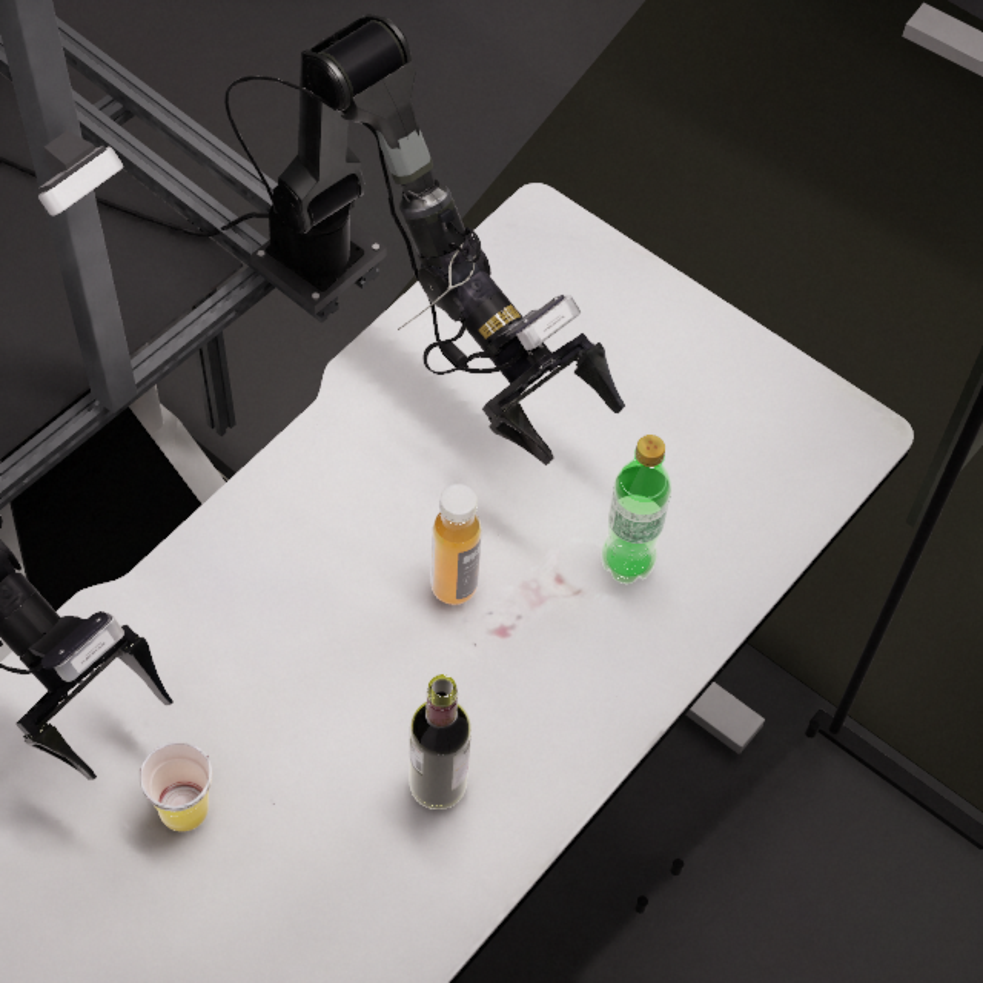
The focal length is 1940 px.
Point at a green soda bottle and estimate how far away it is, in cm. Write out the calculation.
Location: (648, 512)
Endpoints: (608, 513), (663, 524)
Apparent span = sqrt((663 - 608)^2 + (524 - 513)^2) = 56 px
Real span ≈ 6.0 cm
Depth = focal length * real span / apparent span = 1940 * 6.0 / 56 = 207.9 cm
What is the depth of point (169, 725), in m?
2.073
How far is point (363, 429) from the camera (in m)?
2.282
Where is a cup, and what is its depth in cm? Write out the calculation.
Location: (183, 777)
Endpoints: (140, 775), (211, 775)
Apparent span = 211 - 140 = 71 px
Real span ≈ 7.2 cm
Depth = focal length * real span / apparent span = 1940 * 7.2 / 71 = 196.7 cm
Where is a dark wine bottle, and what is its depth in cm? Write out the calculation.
Location: (443, 788)
Endpoints: (410, 740), (469, 743)
Apparent span = sqrt((469 - 410)^2 + (743 - 740)^2) = 59 px
Real span ≈ 5.9 cm
Depth = focal length * real span / apparent span = 1940 * 5.9 / 59 = 194.0 cm
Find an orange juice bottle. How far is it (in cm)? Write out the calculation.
Location: (450, 549)
Endpoints: (431, 554), (480, 557)
Apparent span = sqrt((480 - 431)^2 + (557 - 554)^2) = 49 px
Real span ≈ 5.3 cm
Depth = focal length * real span / apparent span = 1940 * 5.3 / 49 = 209.8 cm
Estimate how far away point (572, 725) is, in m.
2.093
